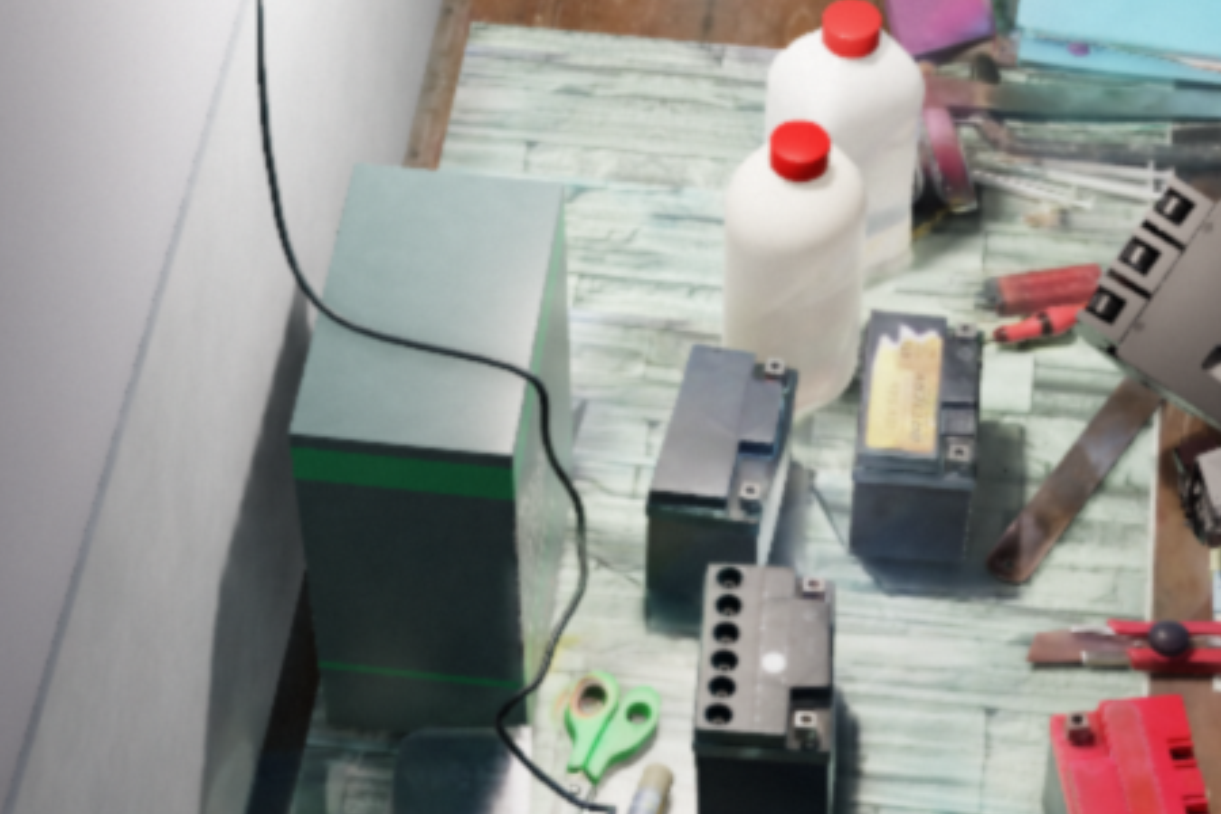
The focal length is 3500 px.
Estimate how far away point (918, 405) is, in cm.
197.0
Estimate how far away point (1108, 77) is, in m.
2.266
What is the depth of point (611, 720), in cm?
192.7
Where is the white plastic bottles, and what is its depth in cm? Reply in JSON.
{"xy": [799, 231], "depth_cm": 195.6}
